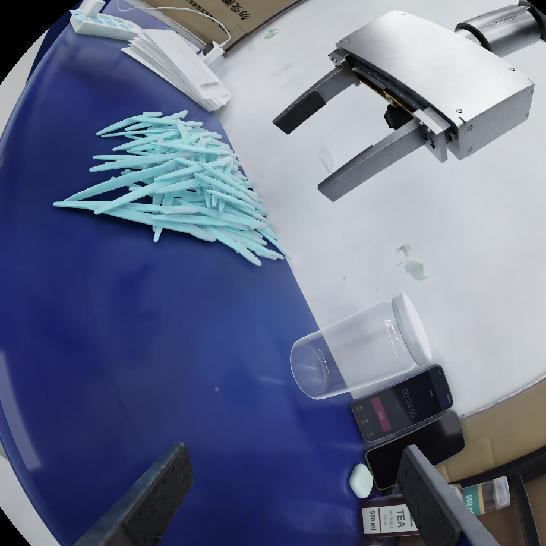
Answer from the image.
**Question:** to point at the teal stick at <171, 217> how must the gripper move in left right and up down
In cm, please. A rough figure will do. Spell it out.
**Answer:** Twelve centimetres left; fifteen centimetres up.

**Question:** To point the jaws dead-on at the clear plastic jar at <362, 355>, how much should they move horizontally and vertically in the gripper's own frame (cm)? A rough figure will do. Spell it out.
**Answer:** Six centimetres right; two centimetres up.

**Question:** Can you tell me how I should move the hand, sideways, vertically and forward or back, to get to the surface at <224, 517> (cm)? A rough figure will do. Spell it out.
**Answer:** Six centimetres left; nine centimetres down; four centimetres forward.

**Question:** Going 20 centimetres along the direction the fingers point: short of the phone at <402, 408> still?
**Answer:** Yes.

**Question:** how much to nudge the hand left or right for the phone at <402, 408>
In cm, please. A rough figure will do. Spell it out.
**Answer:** Fifteen centimetres right.

